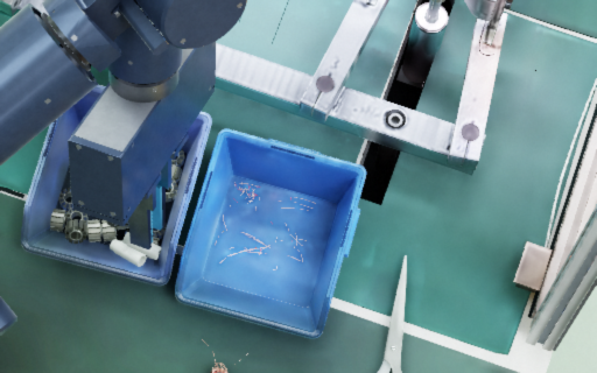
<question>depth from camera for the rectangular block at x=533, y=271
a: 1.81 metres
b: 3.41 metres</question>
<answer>a</answer>
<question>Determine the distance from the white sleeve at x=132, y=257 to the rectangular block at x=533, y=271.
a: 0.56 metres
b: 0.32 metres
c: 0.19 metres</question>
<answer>b</answer>
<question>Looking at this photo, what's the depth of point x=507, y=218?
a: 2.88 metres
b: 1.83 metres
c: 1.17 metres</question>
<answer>b</answer>
